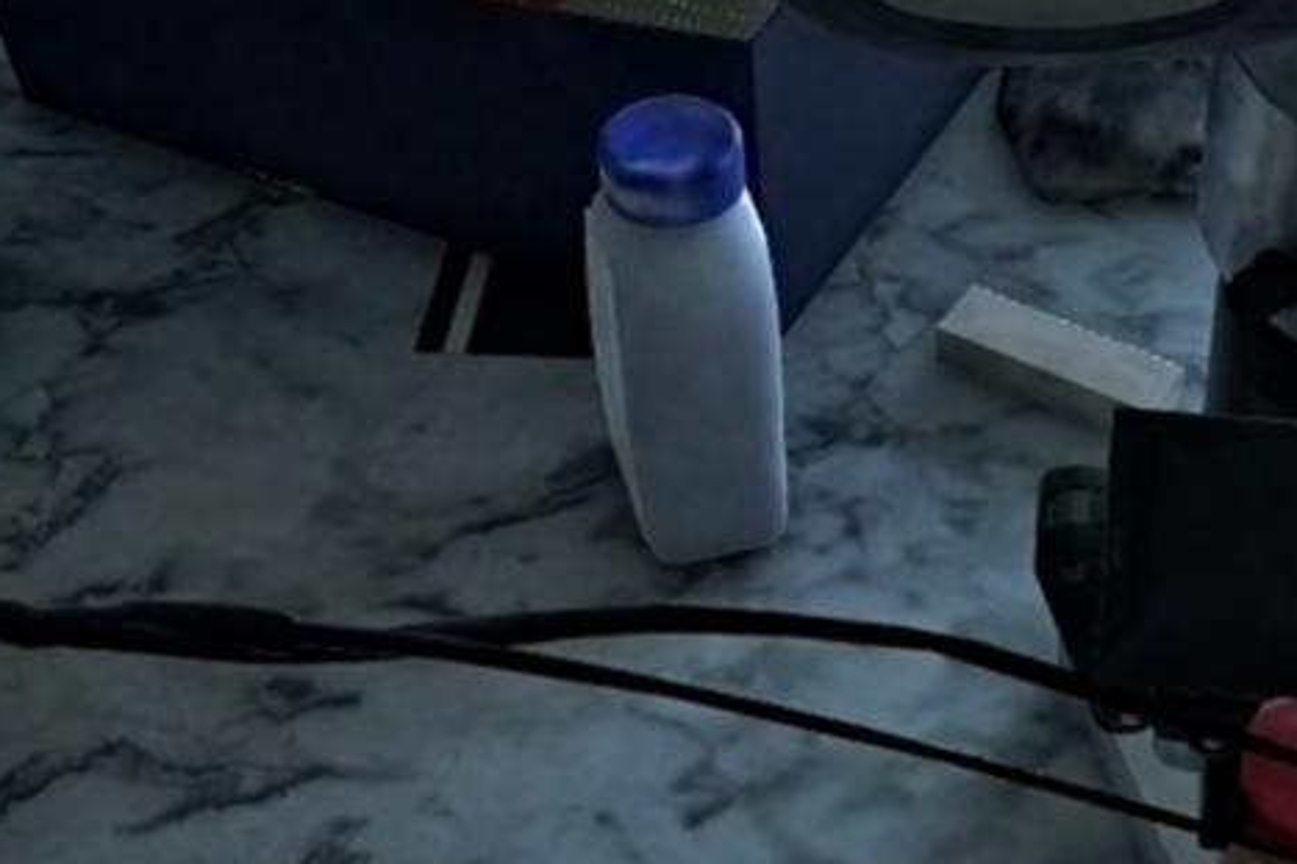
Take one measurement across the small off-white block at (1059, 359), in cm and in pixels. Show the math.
Actual size ≈ 2.7 cm
Edges: (1043, 402), (1073, 325)
Size in pixels = √((1073 − 1043)² + (402 − 325)²) = 83 px
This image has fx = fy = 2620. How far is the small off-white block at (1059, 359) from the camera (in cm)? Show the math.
Distance from the camera = focal length × actual size / size in pixels = 2620 × 2.7 / 83 = 85.2 cm
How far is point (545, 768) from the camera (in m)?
0.72
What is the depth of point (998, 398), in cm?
82.1
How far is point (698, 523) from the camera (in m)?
0.75
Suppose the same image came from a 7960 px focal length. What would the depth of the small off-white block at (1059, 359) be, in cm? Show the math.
Distance from the camera = focal length × actual size / size in pixels = 7960 × 2.7 / 83 = 258.9 cm
